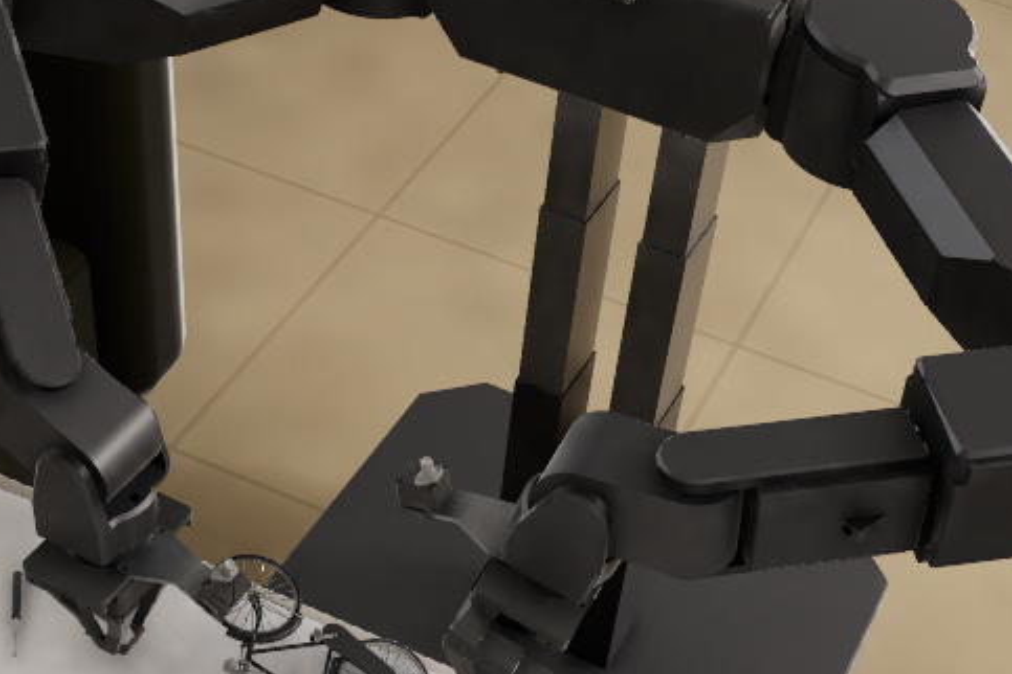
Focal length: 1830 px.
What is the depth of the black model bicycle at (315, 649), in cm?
127.4
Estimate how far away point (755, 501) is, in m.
1.01
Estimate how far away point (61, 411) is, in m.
1.11
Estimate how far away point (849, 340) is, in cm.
275.3
